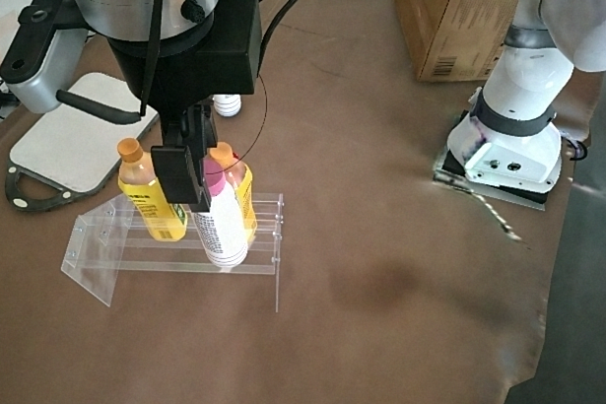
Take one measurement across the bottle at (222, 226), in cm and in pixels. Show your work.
True span ≈ 5.9 cm
Edges: (199, 236), (242, 218)
Span in pixels = √((242 − 199)² + (236 − 218)²) = 47 px
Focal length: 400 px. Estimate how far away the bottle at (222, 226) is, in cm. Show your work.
Distance = focal length × true span / span in pixels = 400 × 5.9 / 47 = 50.2 cm
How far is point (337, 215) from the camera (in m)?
0.807
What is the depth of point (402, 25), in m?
1.053
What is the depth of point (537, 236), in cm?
77.3
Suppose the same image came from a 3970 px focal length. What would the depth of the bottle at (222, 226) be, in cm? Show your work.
Distance = focal length × true span / span in pixels = 3970 × 5.9 / 47 = 498.4 cm
